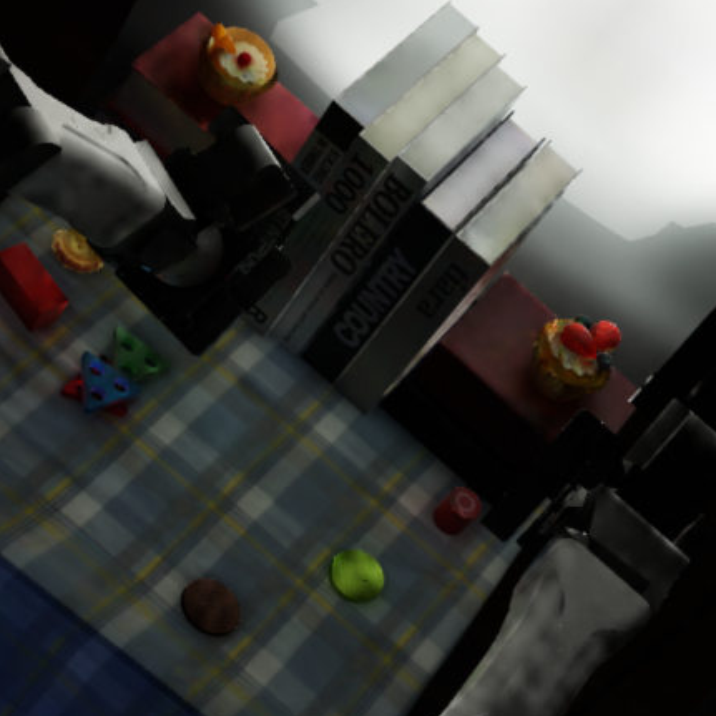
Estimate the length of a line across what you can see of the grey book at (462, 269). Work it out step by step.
True size ≈ 26.1 cm
Opposite edges: (351, 403), (559, 154)
Apparent size = √((559 - 351)² + (403 - 154)²) = 324 px
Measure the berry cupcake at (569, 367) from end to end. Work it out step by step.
True size ≈ 7.2 cm
Opposite edges: (560, 401), (585, 315)
Apparent size = √((585 - 560)² + (401 - 315)²) = 90 px
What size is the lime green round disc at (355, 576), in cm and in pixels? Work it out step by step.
True size ≈ 4.3 cm
Opposite edges: (335, 556), (375, 596)
Apparent size = √((375 - 335)² + (596 - 556)²) = 57 px
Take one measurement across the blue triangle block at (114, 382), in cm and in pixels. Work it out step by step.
True size ≈ 4.2 cm
Opposite edges: (81, 382), (134, 382)
Apparent size = 134 - 81 = 53 px
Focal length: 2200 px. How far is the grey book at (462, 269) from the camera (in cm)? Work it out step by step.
Depth = focal length · true size / apparent size = 2200 · 26.1 / 324 = 177.2 cm
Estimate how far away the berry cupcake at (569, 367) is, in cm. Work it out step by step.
Depth = focal length · true size / apparent size = 2200 · 7.2 / 90 = 176.0 cm
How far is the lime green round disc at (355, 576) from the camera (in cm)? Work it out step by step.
Depth = focal length · true size / apparent size = 2200 · 4.3 / 57 = 166.0 cm
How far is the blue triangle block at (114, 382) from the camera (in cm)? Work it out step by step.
Depth = focal length · true size / apparent size = 2200 · 4.2 / 53 = 174.3 cm
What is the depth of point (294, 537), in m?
1.69
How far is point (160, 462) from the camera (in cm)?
167.0
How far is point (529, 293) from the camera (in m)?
1.81
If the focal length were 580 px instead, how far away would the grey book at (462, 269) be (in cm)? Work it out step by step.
Depth = focal length · true size / apparent size = 580 · 26.1 / 324 = 46.7 cm
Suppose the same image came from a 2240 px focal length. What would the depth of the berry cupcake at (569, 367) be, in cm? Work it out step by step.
Depth = focal length · true size / apparent size = 2240 · 7.2 / 90 = 179.2 cm
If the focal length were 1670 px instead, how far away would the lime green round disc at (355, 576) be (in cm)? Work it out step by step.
Depth = focal length · true size / apparent size = 1670 · 4.3 / 57 = 126.0 cm
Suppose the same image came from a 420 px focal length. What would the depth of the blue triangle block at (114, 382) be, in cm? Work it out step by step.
Depth = focal length · true size / apparent size = 420 · 4.2 / 53 = 33.3 cm
